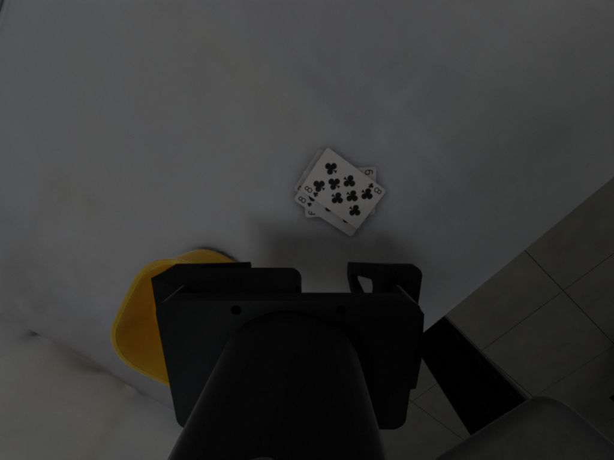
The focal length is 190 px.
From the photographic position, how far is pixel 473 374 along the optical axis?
354 mm

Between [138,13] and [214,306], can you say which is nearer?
[214,306]

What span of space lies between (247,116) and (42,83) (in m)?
0.222

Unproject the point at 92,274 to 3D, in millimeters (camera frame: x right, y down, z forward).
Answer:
(-293, 60, 266)

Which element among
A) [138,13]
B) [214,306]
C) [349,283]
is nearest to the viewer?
[214,306]

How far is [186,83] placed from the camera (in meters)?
0.208

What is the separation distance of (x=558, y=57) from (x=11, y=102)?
582 mm

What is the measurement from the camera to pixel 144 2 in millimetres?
191

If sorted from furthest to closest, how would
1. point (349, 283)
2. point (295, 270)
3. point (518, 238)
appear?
point (518, 238) → point (349, 283) → point (295, 270)

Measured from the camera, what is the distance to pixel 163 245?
0.254 metres

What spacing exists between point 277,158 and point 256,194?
50 millimetres

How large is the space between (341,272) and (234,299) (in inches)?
7.95

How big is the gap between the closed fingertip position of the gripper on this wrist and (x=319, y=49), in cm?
22.2

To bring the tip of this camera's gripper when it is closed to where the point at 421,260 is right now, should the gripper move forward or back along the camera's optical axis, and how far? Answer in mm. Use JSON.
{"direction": "forward", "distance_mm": 74}

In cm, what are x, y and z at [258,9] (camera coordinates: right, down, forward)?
(-4.8, -21.7, 19.1)

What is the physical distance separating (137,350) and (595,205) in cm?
179.2

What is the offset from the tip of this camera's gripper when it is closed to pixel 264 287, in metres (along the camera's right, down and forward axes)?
(-0.011, -0.012, -0.097)

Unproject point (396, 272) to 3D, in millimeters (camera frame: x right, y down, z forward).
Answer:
(47, 22, 102)

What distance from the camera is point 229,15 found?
7.58 inches

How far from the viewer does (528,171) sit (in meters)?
0.224

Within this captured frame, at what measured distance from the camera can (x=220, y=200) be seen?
23.8cm

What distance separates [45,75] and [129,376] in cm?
41.1

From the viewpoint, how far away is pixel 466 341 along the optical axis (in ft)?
1.301

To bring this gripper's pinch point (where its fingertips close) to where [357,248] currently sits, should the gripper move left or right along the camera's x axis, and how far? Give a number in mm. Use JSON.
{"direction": "right", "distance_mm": 72}

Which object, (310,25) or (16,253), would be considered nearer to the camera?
(310,25)

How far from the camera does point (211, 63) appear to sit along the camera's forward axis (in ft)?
0.666

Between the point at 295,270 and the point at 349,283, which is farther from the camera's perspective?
the point at 349,283
